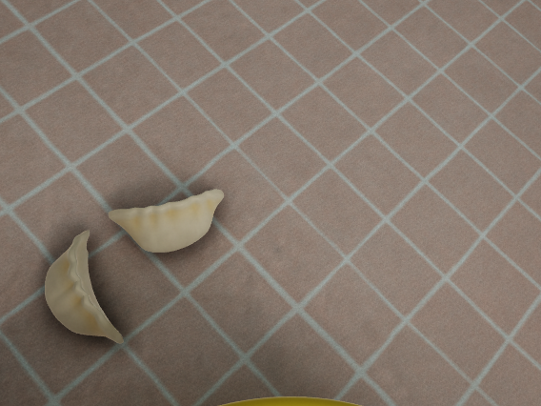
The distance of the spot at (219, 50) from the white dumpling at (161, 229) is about fourteen centimetres.
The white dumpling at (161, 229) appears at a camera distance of twenty-six centimetres.
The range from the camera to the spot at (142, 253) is twenty-eight centimetres.
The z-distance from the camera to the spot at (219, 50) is thirty-four centimetres.
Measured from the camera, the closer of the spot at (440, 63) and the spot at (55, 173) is the spot at (55, 173).
